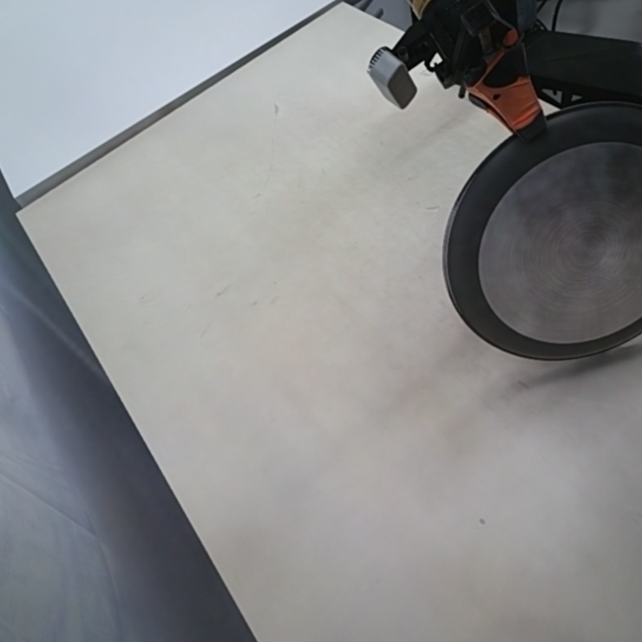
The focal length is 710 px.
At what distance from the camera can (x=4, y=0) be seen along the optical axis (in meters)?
1.76

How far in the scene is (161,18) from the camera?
145.0cm

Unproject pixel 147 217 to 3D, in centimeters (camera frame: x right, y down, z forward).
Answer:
(-26.5, -15.8, 109.0)

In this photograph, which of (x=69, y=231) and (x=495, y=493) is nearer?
(x=495, y=493)

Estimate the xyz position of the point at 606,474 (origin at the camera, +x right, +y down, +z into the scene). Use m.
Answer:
(0.264, 0.141, 0.658)

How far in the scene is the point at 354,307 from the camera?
86.5 centimetres

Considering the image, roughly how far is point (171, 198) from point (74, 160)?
0.25m

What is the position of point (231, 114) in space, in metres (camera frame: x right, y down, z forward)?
(-0.150, -0.343, 1.190)

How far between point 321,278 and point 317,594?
39.3cm

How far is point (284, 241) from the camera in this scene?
96.9 centimetres

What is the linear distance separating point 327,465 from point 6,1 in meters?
1.57

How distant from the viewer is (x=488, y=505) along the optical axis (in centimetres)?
67.3

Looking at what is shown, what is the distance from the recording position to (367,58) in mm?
1172

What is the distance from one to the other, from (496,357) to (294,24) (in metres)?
0.81

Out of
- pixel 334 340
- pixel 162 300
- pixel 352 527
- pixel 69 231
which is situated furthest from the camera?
pixel 69 231

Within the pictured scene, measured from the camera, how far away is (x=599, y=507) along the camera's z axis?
2.109ft

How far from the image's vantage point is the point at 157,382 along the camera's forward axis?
2.905ft

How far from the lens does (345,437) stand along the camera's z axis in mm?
761

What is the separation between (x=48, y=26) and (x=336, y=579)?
1426 mm

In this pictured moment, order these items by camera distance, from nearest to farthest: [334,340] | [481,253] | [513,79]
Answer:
1. [513,79]
2. [481,253]
3. [334,340]

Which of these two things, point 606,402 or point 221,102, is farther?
point 221,102

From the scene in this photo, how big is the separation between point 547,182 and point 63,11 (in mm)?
1387

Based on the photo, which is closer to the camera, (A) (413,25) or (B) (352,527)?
(A) (413,25)
